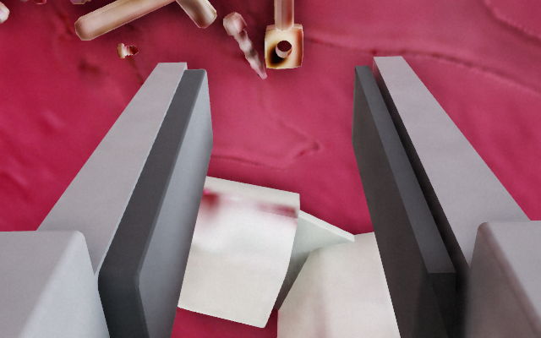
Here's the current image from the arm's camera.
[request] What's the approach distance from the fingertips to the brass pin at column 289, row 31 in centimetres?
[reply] 1.5 cm
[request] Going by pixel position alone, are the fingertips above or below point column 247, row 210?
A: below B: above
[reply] B
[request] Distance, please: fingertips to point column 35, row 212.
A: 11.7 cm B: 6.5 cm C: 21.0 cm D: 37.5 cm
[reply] B
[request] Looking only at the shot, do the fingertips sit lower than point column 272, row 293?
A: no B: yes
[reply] A
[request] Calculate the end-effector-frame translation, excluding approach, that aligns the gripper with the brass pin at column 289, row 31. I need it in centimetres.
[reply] right by 0.2 cm / up by 0.7 cm
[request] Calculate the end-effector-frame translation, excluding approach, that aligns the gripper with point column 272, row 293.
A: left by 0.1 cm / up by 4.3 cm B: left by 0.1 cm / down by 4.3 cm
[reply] B
